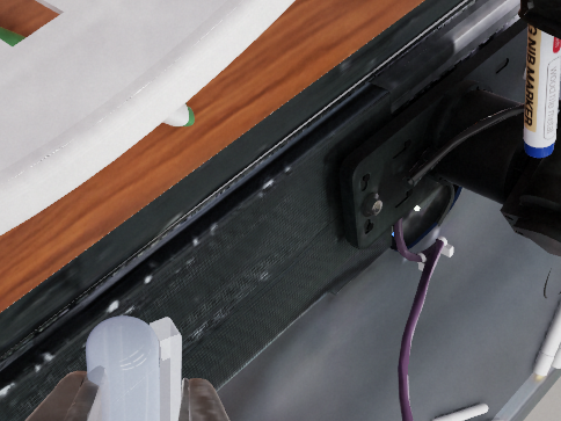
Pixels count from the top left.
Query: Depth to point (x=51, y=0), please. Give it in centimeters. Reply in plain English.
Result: Point (x=51, y=0) appears at a camera distance of 19.4 cm.
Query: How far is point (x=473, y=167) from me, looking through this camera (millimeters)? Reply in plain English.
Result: Seen from the camera, point (x=473, y=167) lies at a depth of 536 mm.
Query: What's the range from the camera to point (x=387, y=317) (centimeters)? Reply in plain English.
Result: The camera is separated from point (x=387, y=317) by 65.5 cm.
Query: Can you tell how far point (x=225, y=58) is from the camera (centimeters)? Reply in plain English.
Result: Point (x=225, y=58) sits 18.2 cm from the camera.
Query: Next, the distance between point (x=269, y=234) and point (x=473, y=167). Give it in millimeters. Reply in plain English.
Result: The straight-line distance between point (x=269, y=234) and point (x=473, y=167) is 134 mm.
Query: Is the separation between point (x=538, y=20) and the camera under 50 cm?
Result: yes
